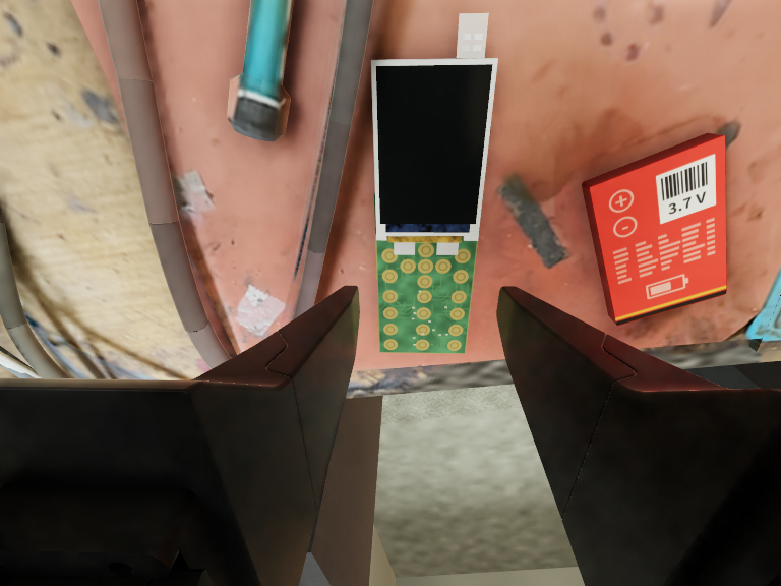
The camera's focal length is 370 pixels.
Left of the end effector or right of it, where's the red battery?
right

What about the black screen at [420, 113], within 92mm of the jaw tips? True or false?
true

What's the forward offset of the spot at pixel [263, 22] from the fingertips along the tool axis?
7mm

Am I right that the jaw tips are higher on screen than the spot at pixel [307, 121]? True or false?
false

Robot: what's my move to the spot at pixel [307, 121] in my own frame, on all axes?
left 35mm / up 48mm / forward 19mm

